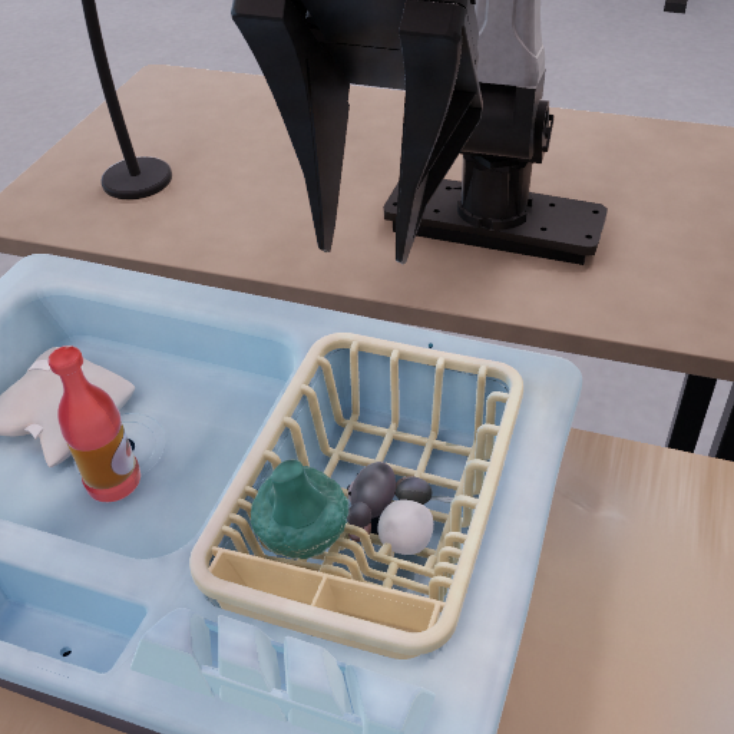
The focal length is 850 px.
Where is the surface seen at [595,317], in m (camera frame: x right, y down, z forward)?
(0.190, -0.041, 0.696)

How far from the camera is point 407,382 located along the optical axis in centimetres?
52.8

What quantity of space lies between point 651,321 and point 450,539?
0.356 meters

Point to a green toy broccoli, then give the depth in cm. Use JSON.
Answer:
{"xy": [317, 503], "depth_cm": 41.6}

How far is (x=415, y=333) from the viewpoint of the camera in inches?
20.78

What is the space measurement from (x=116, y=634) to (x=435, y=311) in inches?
14.83

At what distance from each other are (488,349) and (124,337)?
25.9cm

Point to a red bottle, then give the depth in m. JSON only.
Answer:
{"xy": [109, 469], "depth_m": 0.496}

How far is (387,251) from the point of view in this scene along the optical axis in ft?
2.537

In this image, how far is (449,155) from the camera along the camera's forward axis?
373mm

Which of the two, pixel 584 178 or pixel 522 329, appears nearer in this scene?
pixel 522 329

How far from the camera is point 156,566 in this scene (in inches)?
16.54

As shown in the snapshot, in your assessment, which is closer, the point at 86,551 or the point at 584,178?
the point at 86,551

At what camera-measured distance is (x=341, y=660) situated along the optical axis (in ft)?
1.251

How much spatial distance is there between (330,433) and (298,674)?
205 millimetres

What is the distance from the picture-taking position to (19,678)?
389mm

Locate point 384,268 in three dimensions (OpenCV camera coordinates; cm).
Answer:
(1.6, -8.8, 75.5)

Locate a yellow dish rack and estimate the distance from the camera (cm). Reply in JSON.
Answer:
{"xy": [382, 627], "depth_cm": 38.1}

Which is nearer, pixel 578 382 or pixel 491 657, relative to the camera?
pixel 491 657

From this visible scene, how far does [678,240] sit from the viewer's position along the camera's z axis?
0.764 metres
